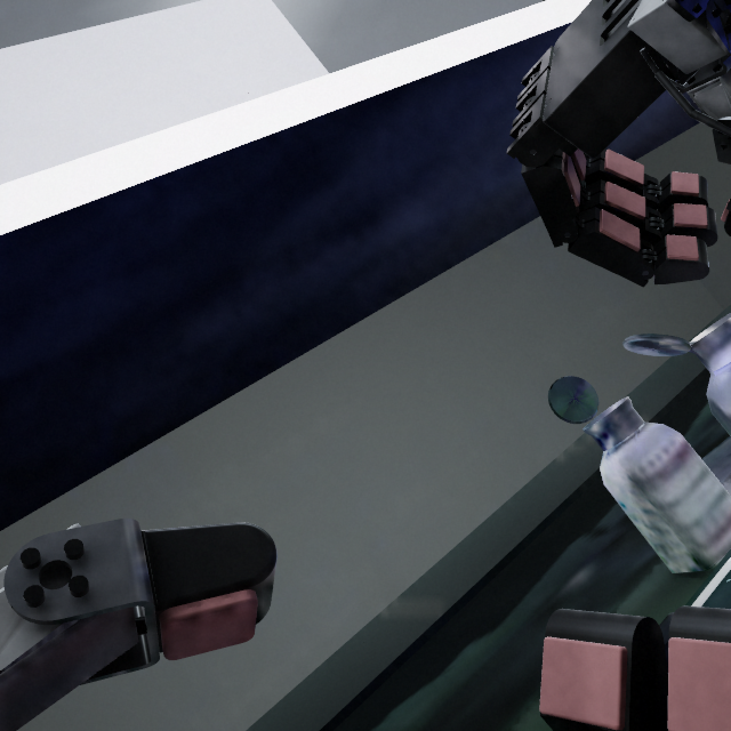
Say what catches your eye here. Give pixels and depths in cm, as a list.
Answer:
- bottle (671, 491): 55.8 cm

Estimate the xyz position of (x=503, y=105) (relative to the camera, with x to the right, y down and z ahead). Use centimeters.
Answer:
(11.9, -22.5, 73.0)

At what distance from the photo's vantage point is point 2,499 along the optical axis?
2.543 ft

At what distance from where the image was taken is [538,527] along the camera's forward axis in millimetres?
1098

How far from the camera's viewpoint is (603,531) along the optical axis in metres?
0.863

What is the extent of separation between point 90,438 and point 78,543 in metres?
0.651

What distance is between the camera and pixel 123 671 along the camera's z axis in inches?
7.47

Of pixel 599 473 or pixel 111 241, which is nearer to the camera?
pixel 111 241

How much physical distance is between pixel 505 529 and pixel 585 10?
87.4 centimetres

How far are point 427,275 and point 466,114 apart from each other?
1.734 ft

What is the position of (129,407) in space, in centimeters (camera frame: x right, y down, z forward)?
(-22.0, 3.9, 78.4)

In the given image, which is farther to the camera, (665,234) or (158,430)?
(158,430)

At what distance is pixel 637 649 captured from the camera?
20.2cm

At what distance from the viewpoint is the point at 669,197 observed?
0.572m

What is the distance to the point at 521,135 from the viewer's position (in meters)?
0.494

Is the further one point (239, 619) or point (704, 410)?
point (704, 410)

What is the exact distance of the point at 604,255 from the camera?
53.6 cm

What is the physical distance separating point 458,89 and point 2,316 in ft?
1.178
